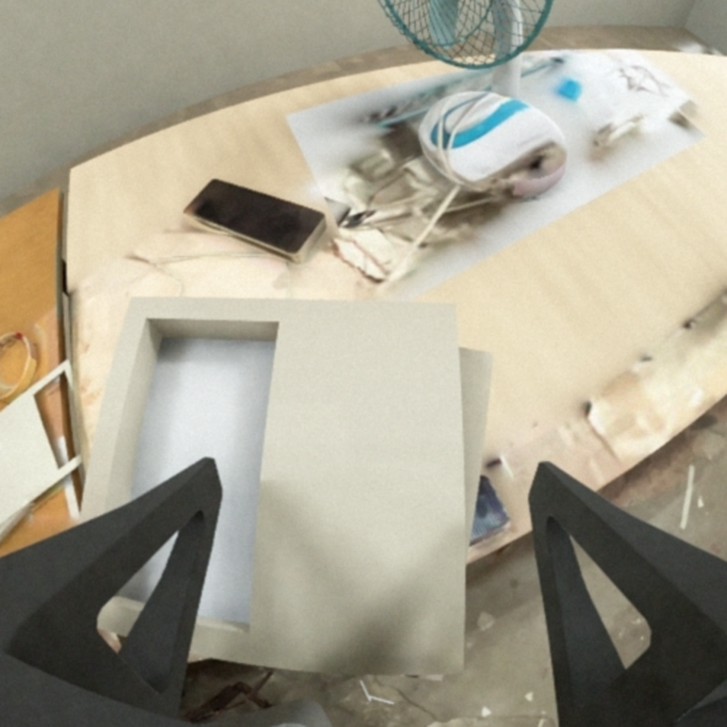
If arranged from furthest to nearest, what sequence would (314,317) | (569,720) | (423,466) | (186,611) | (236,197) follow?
(236,197)
(314,317)
(423,466)
(186,611)
(569,720)

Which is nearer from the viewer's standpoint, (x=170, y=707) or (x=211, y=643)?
(x=170, y=707)

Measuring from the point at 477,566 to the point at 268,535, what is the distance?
1.17 meters

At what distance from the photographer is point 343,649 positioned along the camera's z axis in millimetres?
107

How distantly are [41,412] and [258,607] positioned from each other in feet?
1.45

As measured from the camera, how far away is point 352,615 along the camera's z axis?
0.11 m

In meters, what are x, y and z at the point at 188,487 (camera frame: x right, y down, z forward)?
(-0.040, 0.029, 0.096)

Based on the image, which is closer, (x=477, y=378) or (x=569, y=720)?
(x=569, y=720)

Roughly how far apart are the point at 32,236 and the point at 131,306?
0.56 m

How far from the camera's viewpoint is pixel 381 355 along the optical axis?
0.471ft

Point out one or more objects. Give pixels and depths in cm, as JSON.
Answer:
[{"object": "black rectangular slab", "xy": [278, 226], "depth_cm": 45.0}]

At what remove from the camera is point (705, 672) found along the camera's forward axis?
0.124 ft

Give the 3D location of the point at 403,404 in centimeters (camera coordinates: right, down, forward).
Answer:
(1.2, 1.3, 13.7)

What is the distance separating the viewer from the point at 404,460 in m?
0.13

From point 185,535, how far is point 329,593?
1.67 inches

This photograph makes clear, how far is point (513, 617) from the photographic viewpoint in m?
1.05

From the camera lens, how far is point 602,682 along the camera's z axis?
0.07 m

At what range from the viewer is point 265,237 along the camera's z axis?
44.4cm
